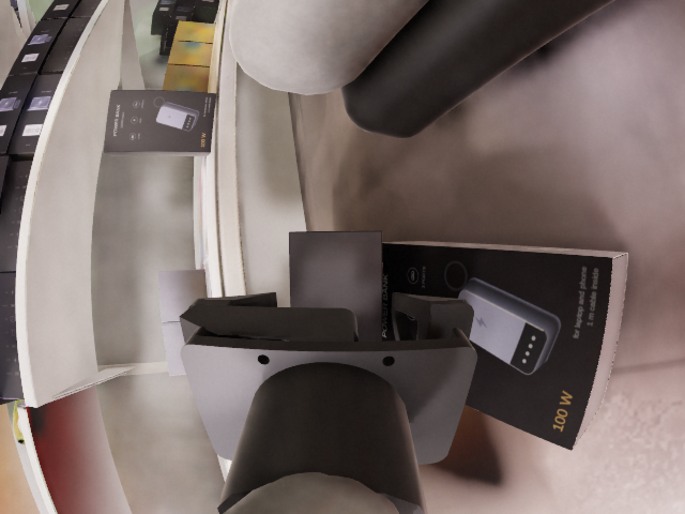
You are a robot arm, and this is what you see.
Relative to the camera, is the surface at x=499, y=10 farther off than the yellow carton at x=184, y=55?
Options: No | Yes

No

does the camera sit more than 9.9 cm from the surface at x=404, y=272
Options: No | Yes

Yes

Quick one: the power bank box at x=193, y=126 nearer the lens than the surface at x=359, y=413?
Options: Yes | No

No

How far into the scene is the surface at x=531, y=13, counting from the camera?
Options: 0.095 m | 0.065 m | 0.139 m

0.095 m

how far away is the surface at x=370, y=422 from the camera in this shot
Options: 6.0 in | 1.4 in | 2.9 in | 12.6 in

2.9 in

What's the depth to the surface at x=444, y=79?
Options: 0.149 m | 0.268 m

0.149 m

